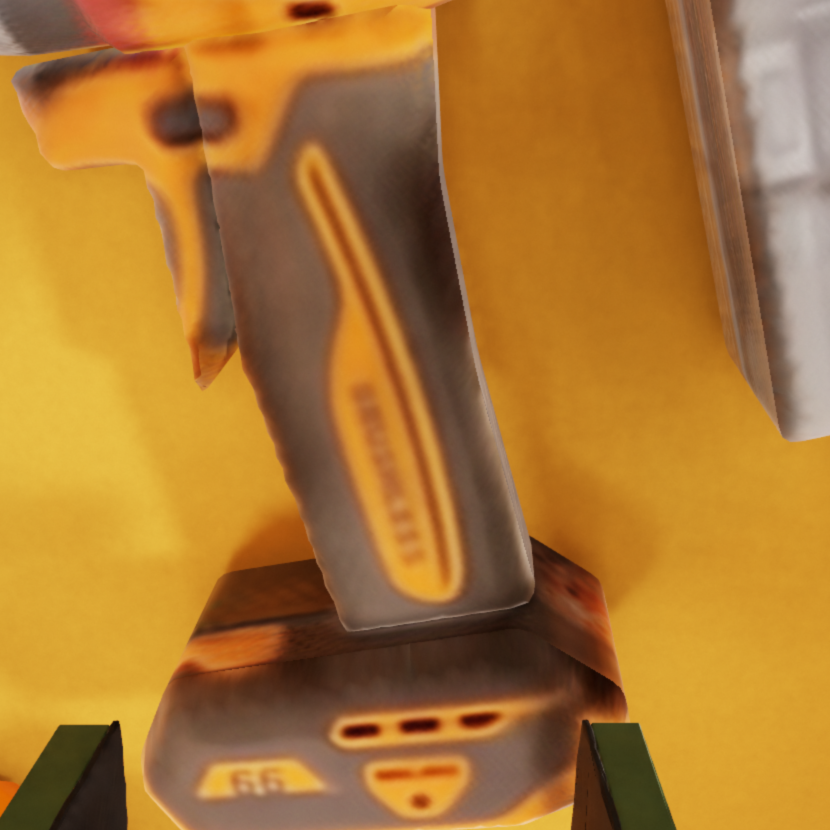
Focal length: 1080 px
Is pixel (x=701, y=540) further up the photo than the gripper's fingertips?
Yes.
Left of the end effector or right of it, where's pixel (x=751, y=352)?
Right for pixel (x=751, y=352).
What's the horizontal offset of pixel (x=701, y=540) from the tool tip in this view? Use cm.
Estimate: 7.8 cm right.
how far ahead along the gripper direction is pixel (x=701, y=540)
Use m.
Approx. 0.102 m.
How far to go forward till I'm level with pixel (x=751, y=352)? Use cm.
About 5.2 cm along the axis.
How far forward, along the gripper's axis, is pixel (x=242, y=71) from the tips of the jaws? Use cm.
Looks like 3.8 cm.
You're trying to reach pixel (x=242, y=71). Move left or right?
Left for pixel (x=242, y=71).
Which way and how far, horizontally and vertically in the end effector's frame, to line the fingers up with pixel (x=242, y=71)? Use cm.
Go 2.1 cm left and 10.8 cm up.
